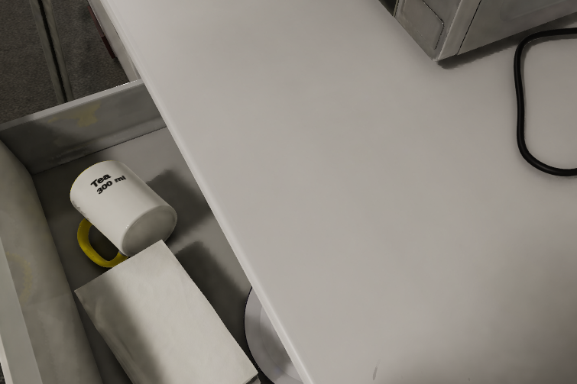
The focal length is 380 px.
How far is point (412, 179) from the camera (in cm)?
34.4
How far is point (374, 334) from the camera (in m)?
0.284
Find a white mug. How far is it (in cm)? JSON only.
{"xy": [116, 206], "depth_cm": 44.3}
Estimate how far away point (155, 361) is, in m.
0.417
